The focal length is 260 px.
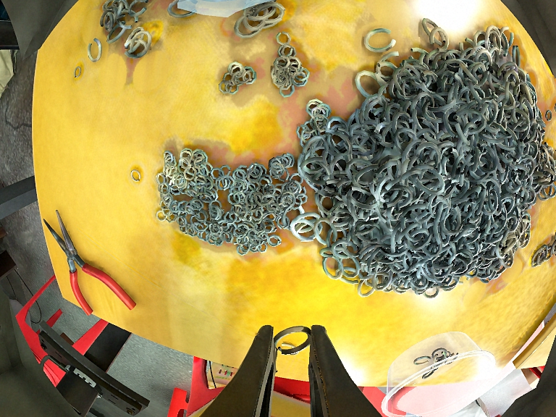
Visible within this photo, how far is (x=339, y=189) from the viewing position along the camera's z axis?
139mm

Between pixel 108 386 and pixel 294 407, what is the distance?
280 millimetres

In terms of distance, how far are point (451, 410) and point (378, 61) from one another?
0.861m

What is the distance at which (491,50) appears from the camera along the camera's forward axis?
0.096 meters

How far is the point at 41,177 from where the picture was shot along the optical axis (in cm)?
17.1

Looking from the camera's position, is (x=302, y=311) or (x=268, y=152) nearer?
(x=268, y=152)

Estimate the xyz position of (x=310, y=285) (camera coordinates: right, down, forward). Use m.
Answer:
(0.023, 0.055, 0.177)

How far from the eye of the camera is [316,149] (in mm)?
139

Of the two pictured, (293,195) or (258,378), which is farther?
(293,195)

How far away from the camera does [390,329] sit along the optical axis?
188mm

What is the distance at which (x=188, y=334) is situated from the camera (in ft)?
0.700

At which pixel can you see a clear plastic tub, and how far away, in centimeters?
[480, 362], 17.0 centimeters

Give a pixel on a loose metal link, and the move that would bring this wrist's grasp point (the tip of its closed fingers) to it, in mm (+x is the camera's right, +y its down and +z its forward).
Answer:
(305,330), offset (5, -3, -2)

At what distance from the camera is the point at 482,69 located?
9.8cm

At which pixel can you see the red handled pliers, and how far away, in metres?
[98,273], 0.191 metres

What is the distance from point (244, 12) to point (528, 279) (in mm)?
316

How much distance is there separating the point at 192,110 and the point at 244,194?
0.060 m

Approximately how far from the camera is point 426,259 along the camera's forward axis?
0.133 metres

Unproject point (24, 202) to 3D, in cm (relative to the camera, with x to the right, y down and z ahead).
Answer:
(-59.3, -1.4, 39.8)

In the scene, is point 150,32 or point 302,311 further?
point 302,311
